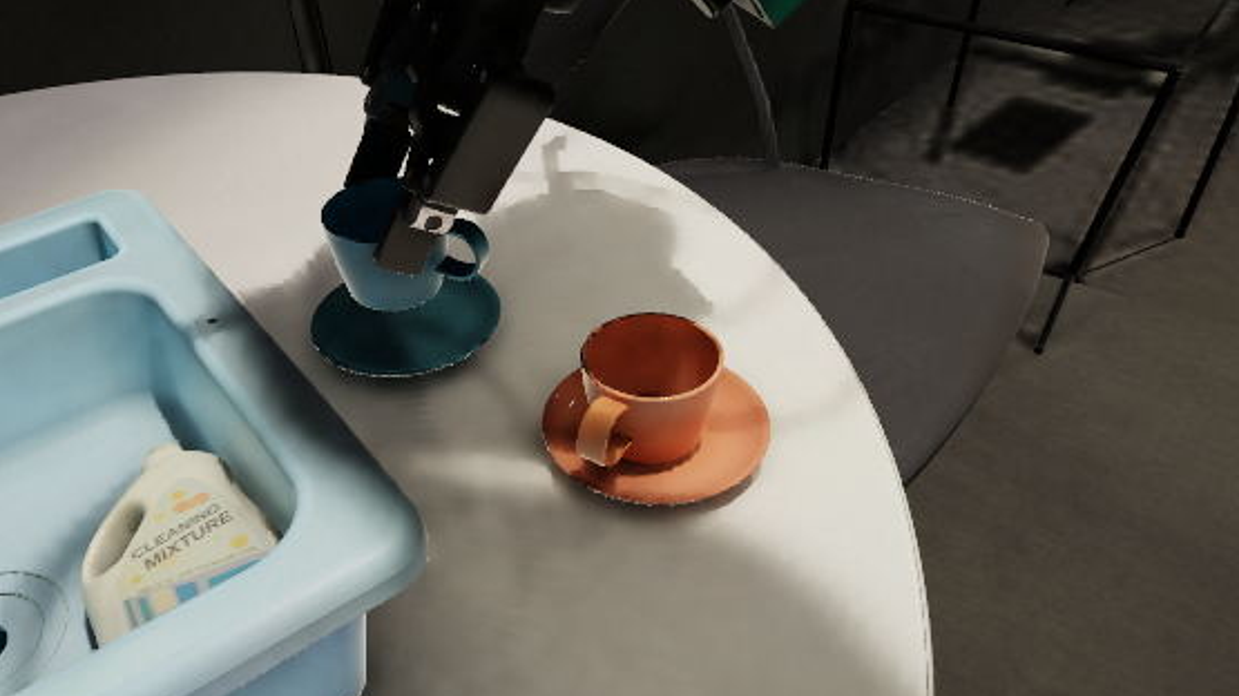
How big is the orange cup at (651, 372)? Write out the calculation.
Real size ≈ 6.6 cm
Edge pixels: (647, 463), (654, 312)
Apparent size = √((654 - 647)² + (463 - 312)²) = 151 px
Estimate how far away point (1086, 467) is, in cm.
179.2
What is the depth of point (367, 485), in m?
0.27
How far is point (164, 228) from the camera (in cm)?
38.9
